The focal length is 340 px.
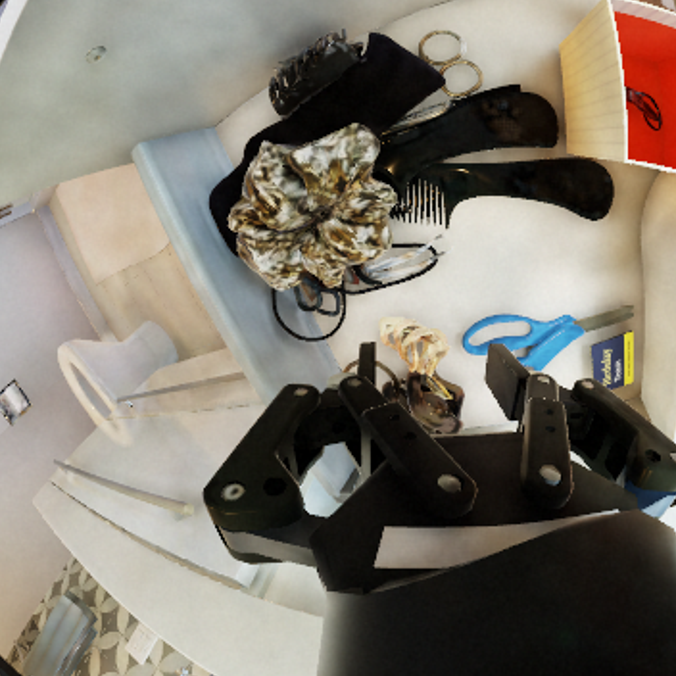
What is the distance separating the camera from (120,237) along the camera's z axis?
119.4 cm

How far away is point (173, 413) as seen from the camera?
0.575 m

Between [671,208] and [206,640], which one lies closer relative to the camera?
[671,208]

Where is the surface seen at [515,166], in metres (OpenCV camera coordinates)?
(0.106, -0.106, 0.171)

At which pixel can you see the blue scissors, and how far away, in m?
[569,329], 0.203 m

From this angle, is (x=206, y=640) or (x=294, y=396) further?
(x=206, y=640)

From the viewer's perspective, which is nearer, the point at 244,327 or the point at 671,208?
the point at 671,208

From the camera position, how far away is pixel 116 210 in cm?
112.7

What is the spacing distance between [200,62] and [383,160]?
0.120m

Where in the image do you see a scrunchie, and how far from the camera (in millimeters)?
(312,187), 168 millimeters

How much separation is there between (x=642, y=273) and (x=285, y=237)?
24.1cm

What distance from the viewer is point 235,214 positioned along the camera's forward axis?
7.11 inches

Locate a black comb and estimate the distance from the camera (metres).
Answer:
[484, 118], 0.158 metres

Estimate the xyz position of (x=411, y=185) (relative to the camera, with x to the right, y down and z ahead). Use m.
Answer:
(0.046, -0.099, 0.204)

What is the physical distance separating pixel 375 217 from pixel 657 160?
19.1 cm

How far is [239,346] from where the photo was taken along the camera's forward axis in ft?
0.773

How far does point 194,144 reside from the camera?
0.213 meters

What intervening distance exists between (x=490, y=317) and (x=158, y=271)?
1.314 m

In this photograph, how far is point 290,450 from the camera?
9.8 cm

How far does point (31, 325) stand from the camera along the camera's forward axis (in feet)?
3.929
